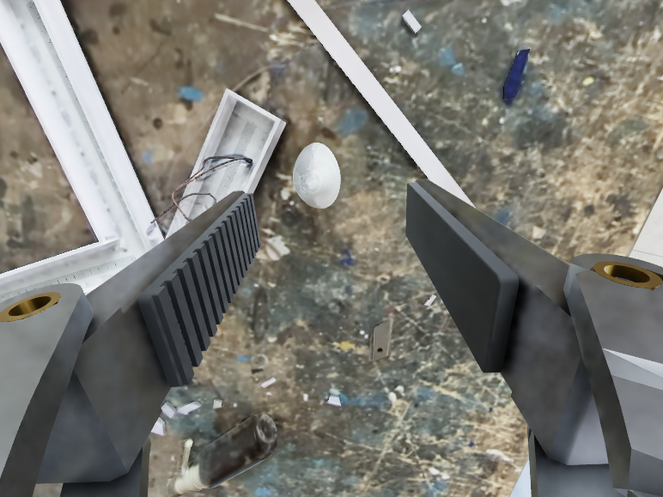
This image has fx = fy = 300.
Query: Could you figure out which of the brown spray bottle at (210, 463) and the blue scrap at (517, 78) is farther away?
Result: The brown spray bottle.
Query: distance between the brown spray bottle at (210, 463) and the blue scrap at (517, 78)?
Result: 417 millimetres.
Query: Which one is closer up, the spot at (320, 391) or the spot at (208, 20)?
Result: The spot at (208, 20).
Query: The spot at (141, 148) — depth?
Result: 240 millimetres.
Query: Need to know if the spot at (68, 276) is further from the camera than the spot at (638, 35).
Result: Yes.
Query: How far from the spot at (560, 47) is the spot at (372, 99)?
Result: 140 millimetres.
Query: How far off is the spot at (638, 35) from the spot at (208, 20)?
Result: 311 millimetres.
Query: Tell me the distance between the camera and the spot at (560, 47).
Result: 207 millimetres.
